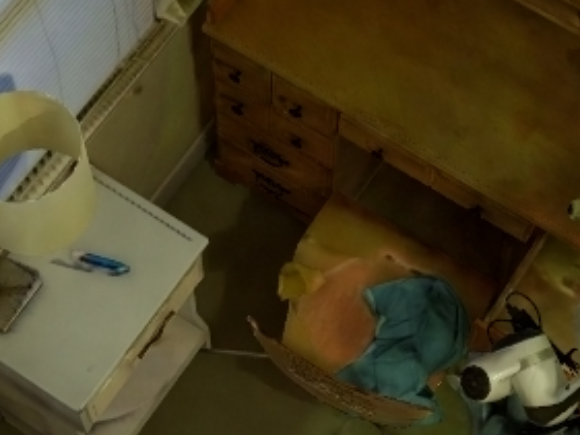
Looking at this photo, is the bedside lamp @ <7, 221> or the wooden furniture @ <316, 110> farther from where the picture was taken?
The wooden furniture
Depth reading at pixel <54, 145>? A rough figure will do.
3.0 m
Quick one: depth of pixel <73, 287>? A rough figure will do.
3.3 m
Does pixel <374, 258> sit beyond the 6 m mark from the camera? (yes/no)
No
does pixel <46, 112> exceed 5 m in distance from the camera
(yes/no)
No
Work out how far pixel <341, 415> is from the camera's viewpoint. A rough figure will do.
3.9 m
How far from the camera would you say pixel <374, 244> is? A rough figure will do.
3.7 m
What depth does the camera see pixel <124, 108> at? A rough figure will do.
3.6 m
